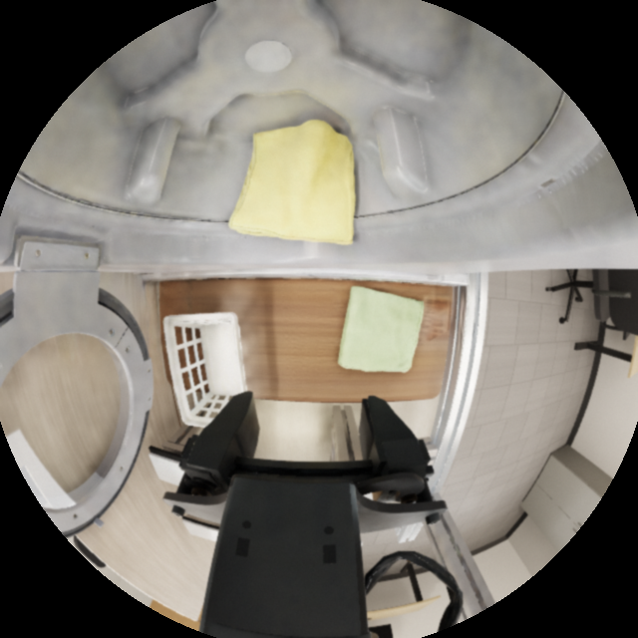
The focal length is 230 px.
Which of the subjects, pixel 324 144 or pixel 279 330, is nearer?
pixel 324 144

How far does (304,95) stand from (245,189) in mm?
93

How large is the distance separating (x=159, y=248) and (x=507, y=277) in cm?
169.5

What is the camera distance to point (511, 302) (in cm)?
115.7

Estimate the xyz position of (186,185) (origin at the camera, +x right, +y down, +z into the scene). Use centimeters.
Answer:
(-11.0, -11.0, 14.7)

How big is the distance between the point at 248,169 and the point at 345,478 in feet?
0.737

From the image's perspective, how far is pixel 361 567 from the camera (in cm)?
2.3

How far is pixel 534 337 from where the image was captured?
1188mm

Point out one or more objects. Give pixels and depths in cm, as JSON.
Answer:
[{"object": "green cloth", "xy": [385, 321], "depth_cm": 29.5}, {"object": "white basket", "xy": [216, 352], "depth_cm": 30.7}, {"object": "yellow cloth", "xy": [290, 178], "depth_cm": 15.8}]

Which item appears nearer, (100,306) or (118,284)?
(100,306)

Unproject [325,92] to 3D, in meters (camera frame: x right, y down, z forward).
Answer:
(0.004, -0.146, 0.098)

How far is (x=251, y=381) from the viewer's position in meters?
0.314

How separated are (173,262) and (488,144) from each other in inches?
9.45

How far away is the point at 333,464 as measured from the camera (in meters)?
0.075

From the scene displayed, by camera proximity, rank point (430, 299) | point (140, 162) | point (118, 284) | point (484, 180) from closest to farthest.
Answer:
point (484, 180), point (140, 162), point (118, 284), point (430, 299)

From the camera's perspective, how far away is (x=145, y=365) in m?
0.200

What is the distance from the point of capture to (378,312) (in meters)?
0.294

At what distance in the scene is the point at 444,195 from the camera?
113 mm
